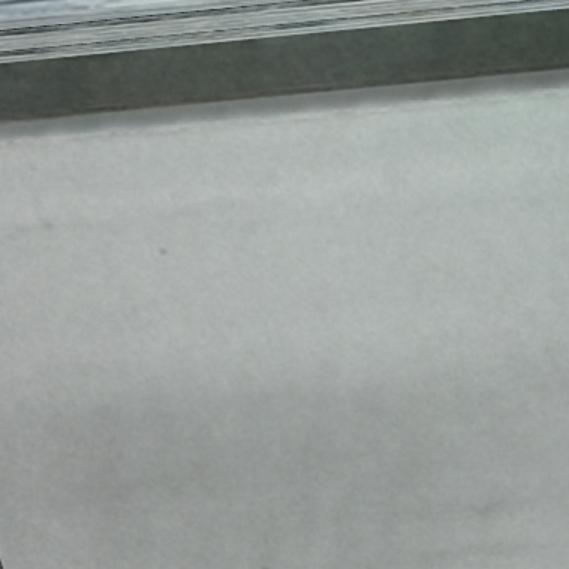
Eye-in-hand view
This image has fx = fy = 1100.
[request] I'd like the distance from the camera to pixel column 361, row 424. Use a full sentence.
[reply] From where the picture was taken, pixel column 361, row 424 is about 52.3cm away.
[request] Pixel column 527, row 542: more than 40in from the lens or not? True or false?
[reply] False.
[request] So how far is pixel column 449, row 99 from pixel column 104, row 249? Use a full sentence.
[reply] Going straight from pixel column 449, row 99 to pixel column 104, row 249 covers 18.4cm.
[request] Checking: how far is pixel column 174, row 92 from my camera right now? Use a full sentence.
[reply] In this image, the depth of pixel column 174, row 92 is roughly 54.7cm.
